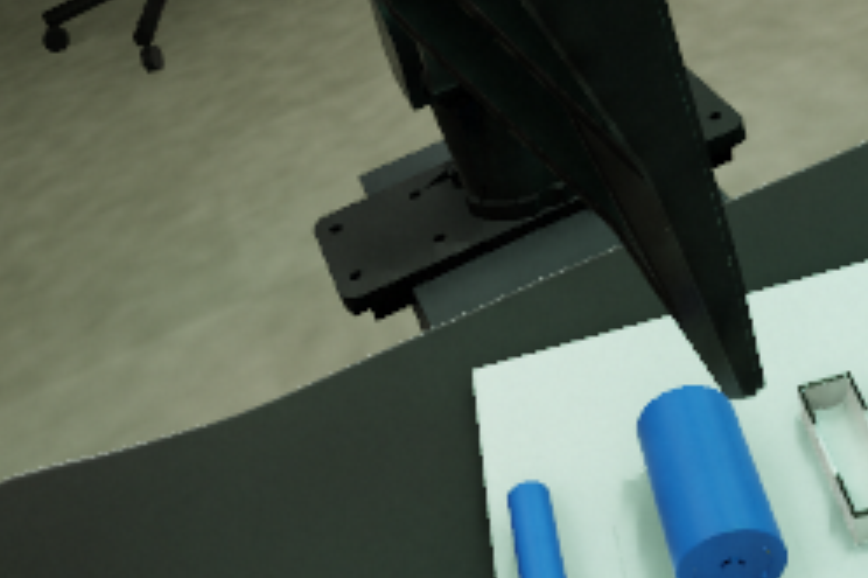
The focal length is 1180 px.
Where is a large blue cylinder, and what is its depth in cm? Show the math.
Location: (729, 534)
Opposite edges: (658, 511), (759, 478)
Apparent size = √((759 − 658)² + (511 − 478)²) = 106 px
Real size ≈ 3.2 cm
Depth = focal length × real size ÷ apparent size = 1180 × 3.2 ÷ 106 = 35.6 cm
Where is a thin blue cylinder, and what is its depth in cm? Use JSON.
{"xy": [530, 506], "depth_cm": 37.6}
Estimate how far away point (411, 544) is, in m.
0.402
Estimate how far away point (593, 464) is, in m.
0.402
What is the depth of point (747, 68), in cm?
197.2
